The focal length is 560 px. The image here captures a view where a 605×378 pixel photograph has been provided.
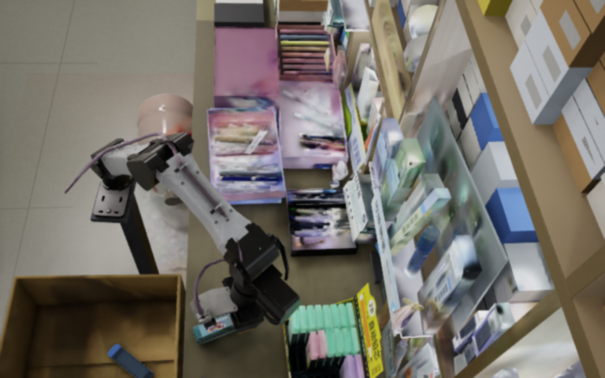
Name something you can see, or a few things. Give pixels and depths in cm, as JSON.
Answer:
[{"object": "pink box", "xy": [248, 57], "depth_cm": 147.5}, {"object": "dark pen tray", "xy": [329, 246], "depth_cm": 126.4}]

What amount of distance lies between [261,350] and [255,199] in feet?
1.154

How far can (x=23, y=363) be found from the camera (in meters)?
1.195

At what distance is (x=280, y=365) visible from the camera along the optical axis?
3.680ft

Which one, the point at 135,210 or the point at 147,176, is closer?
the point at 147,176

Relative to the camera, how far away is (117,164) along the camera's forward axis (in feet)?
3.716

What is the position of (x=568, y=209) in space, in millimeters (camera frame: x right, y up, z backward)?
(254, -19, -533)

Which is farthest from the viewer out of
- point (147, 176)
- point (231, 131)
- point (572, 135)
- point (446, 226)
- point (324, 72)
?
point (324, 72)

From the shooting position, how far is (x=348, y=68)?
4.806ft

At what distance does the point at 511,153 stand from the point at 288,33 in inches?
44.28

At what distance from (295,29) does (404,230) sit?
0.949 meters

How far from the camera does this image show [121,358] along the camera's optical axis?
1.220m

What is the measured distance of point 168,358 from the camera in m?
1.237

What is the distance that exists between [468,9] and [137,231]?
3.515ft

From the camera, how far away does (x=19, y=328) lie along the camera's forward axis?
1179mm

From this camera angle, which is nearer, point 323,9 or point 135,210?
point 135,210

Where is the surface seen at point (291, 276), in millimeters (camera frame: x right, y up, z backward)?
(-23, -192, -1232)

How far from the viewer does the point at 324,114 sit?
57.30 inches
